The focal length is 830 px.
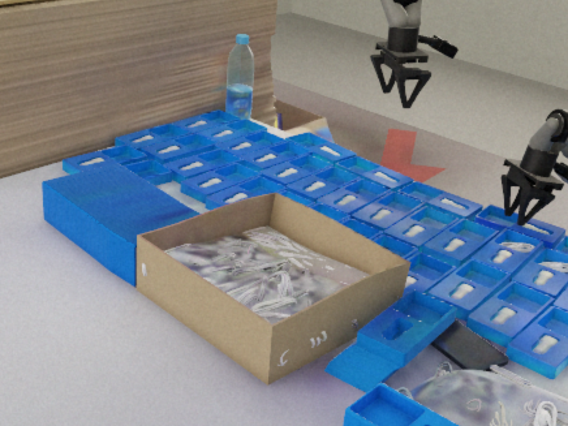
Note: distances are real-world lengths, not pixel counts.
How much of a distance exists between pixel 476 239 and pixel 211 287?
63.0 cm

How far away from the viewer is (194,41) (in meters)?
1.979

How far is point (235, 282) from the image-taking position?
1.337 meters

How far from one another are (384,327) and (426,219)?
516mm

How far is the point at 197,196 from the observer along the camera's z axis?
1666 mm

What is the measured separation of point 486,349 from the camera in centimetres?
126.3

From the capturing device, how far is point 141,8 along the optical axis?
1.821 m

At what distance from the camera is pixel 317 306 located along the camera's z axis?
3.880ft

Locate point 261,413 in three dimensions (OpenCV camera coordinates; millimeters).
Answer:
(-30, 267, 1107)

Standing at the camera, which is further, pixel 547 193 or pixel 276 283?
pixel 547 193

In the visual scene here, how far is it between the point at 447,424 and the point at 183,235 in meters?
0.565

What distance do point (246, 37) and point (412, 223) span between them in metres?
0.687

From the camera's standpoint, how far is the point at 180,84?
2.004 m

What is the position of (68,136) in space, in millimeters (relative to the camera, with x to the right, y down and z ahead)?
(-464, -165, 1792)

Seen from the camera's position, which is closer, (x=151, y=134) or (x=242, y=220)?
(x=242, y=220)

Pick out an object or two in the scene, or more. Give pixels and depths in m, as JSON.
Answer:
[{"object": "blue box", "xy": [104, 194], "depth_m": 1.478}, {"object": "brown cardboard box", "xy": [252, 330], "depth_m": 1.157}, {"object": "blue tray", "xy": [519, 261], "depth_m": 1.498}]

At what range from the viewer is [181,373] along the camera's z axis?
1171mm

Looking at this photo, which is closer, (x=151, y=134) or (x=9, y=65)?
(x=9, y=65)
